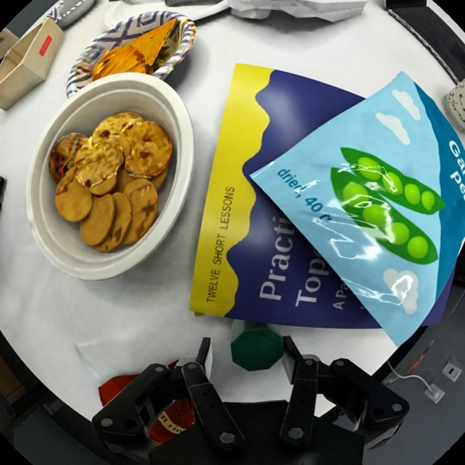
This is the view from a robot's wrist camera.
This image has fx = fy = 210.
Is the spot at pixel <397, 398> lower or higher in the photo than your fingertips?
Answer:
Lower
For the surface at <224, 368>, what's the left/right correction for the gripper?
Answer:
Left 1.8 cm
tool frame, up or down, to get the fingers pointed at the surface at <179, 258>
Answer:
Up
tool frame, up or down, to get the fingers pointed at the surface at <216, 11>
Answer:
Up
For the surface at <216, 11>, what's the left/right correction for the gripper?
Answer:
Left 3.0 cm
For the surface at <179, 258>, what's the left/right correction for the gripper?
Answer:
Left 5.6 cm
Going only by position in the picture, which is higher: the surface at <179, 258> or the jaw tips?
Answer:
The surface at <179, 258>
